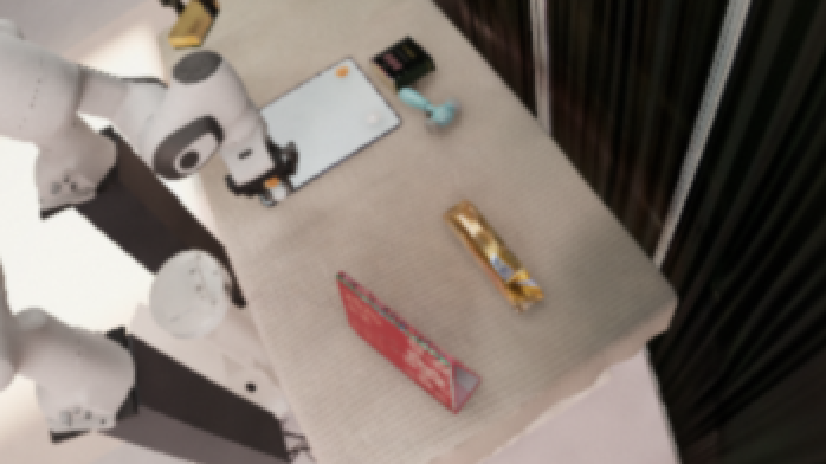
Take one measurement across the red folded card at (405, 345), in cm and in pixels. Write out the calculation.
Physical size ≈ 24.0 cm
Edge pixels: (341, 294), (469, 397)
Size in the image = √((469 - 341)² + (397 - 294)²) = 164 px
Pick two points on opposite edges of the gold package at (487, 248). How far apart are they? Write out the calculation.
Physical size ≈ 20.6 cm
Edge pixels: (455, 206), (531, 305)
Size in the image = √((531 - 455)² + (305 - 206)²) = 125 px
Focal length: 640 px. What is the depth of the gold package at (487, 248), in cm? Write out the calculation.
Distance = focal length · physical size / size in the image = 640 · 20.6 / 125 = 105.5 cm
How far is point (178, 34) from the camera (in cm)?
107.2
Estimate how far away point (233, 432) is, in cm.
128.6
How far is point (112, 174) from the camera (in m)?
1.175
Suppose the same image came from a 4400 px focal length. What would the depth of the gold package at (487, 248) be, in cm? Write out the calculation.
Distance = focal length · physical size / size in the image = 4400 · 20.6 / 125 = 725.1 cm
